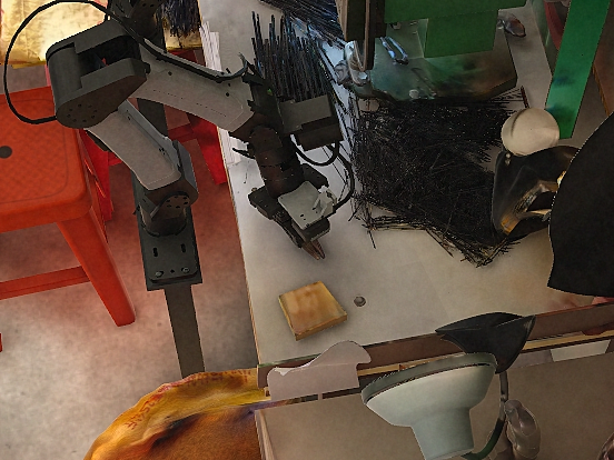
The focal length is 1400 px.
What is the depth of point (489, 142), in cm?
212.4
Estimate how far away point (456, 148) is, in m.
2.106
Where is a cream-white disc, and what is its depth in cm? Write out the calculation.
Pixel: (517, 132)
Opposite edges: (501, 131), (559, 131)
Apparent size = 559 − 501 = 58 px
Physical size ≈ 8.4 cm
Distance = focal length × physical size / apparent size = 1400 × 8.4 / 58 = 202.8 cm
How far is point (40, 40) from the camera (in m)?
2.434
